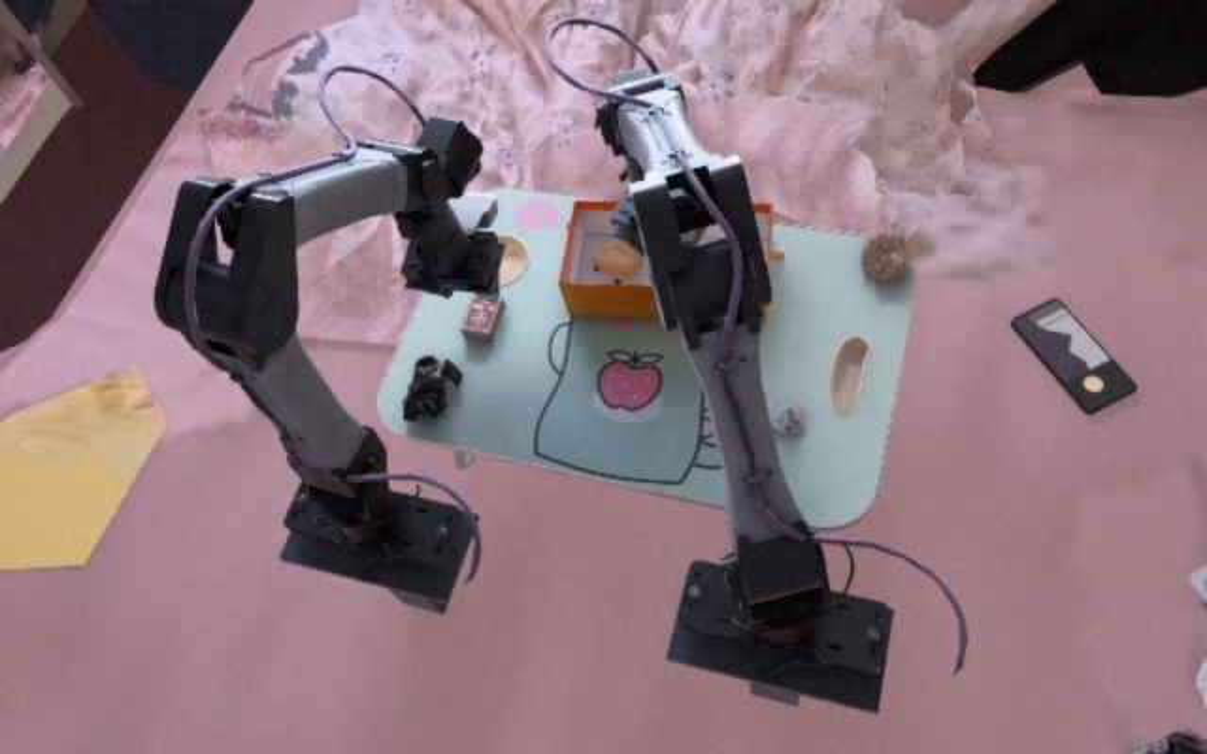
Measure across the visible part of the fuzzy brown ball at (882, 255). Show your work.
Actual span ≈ 5.9 cm
Edge pixels: (866, 239), (901, 274)
Apparent span = √((901 − 866)² + (274 − 239)²) = 49 px
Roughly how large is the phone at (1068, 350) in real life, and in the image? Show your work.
Actual span ≈ 15.8 cm
Edge pixels: (1033, 308), (1114, 403)
Apparent span = √((1114 − 1033)² + (403 − 308)²) = 125 px
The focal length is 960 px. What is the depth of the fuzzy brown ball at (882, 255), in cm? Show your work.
Depth = focal length × actual span ÷ apparent span = 960 × 5.9 ÷ 49 = 115.6 cm
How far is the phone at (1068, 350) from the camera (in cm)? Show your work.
Depth = focal length × actual span ÷ apparent span = 960 × 15.8 ÷ 125 = 121.3 cm
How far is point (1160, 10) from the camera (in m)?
1.492
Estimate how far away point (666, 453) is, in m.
1.102
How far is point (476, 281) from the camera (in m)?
1.075
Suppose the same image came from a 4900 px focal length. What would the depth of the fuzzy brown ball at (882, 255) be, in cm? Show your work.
Depth = focal length × actual span ÷ apparent span = 4900 × 5.9 ÷ 49 = 590.0 cm
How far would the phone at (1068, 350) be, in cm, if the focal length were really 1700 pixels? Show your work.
Depth = focal length × actual span ÷ apparent span = 1700 × 15.8 ÷ 125 = 214.9 cm
